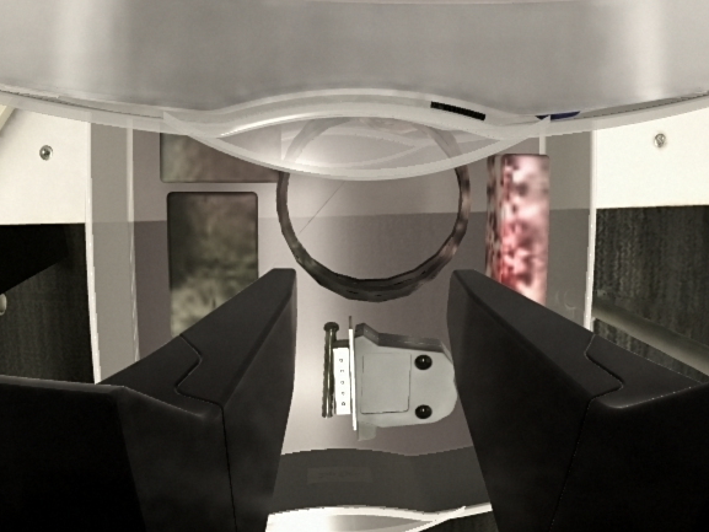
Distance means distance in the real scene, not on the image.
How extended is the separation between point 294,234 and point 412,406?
0.071 metres

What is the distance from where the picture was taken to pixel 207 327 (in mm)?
79

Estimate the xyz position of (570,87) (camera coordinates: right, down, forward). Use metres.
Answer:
(0.040, -0.032, 0.109)

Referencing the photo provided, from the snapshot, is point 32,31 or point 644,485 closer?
point 644,485

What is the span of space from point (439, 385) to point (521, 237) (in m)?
0.056

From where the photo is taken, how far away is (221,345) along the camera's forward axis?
2.88 inches

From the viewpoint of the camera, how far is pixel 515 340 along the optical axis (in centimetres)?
7.9

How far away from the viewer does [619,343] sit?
1.212 metres

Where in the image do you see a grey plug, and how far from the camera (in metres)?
(393, 385), 0.212 metres

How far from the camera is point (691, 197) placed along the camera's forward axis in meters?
0.296

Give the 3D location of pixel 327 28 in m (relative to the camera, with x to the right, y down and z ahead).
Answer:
(-0.005, -0.041, 0.105)

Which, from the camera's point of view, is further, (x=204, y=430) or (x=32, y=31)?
(x=32, y=31)

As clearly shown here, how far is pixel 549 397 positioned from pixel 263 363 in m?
0.034

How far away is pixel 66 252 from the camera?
3.588 ft

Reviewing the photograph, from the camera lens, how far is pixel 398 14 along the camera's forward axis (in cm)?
10.5

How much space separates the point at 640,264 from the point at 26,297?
1.207 meters

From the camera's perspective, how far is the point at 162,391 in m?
0.061

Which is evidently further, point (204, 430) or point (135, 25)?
point (135, 25)
